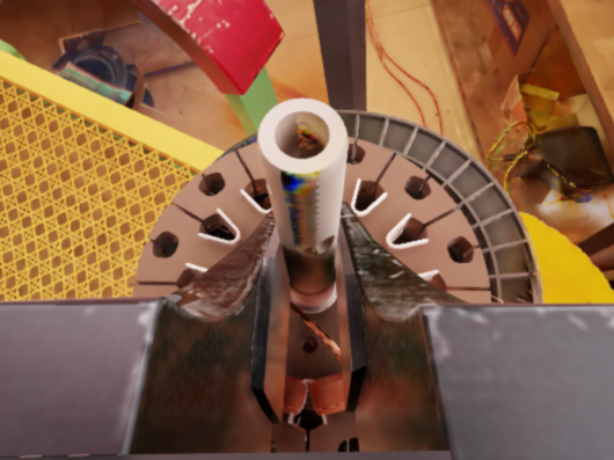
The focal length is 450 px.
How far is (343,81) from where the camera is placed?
598mm

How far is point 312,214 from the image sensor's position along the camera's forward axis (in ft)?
0.27

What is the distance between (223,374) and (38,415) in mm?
30

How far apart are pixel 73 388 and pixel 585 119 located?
3.118 ft

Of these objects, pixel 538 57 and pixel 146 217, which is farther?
pixel 538 57

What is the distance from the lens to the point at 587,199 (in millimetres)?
742

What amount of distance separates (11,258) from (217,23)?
339 mm

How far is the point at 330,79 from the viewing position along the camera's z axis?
0.61m

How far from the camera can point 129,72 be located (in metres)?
0.95

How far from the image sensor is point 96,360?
35 millimetres

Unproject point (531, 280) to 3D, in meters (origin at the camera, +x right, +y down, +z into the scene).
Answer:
(0.089, 0.020, 0.174)

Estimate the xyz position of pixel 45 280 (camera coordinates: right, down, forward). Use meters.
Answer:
(-0.244, 0.048, 0.426)

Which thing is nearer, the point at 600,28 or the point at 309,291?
the point at 309,291

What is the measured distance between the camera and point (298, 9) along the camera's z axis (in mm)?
1036

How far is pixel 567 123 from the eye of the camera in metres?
0.76

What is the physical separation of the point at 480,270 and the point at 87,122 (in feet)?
1.47

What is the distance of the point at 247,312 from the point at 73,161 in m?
0.45

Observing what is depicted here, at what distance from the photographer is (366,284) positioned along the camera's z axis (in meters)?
0.09

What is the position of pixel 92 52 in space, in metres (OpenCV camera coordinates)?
(-0.462, -0.382, 0.979)

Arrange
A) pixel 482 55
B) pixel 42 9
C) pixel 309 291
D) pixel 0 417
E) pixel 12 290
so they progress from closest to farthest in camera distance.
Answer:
pixel 0 417 < pixel 309 291 < pixel 12 290 < pixel 482 55 < pixel 42 9

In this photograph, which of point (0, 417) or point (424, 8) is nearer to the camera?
point (0, 417)

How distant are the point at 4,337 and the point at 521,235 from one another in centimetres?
18.1

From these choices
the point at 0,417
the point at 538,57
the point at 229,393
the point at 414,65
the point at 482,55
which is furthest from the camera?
the point at 414,65
